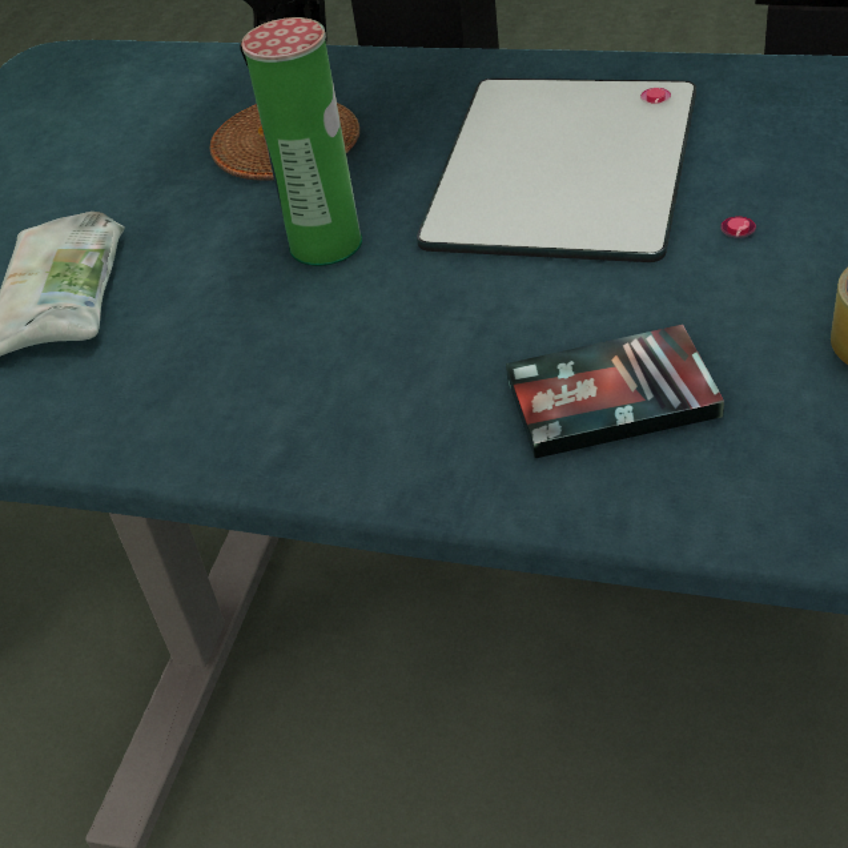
1. Tell which is farther away: the green chips can at (284, 108) or the white board at (514, 147).
the white board
2. How much is the width of the green chips can at (284, 108)? Give it in mm.
66 mm
